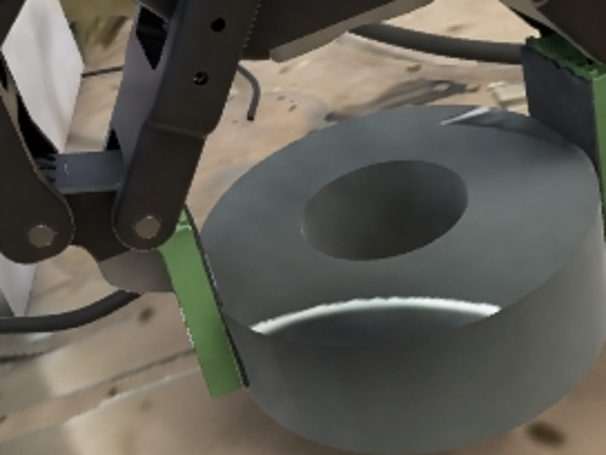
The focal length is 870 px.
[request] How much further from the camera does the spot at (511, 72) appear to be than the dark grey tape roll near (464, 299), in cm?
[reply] The spot at (511, 72) is farther by 14.5 cm.
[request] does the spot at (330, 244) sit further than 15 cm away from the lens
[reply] yes
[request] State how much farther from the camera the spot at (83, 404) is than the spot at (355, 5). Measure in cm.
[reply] Depth difference is 7.3 cm.
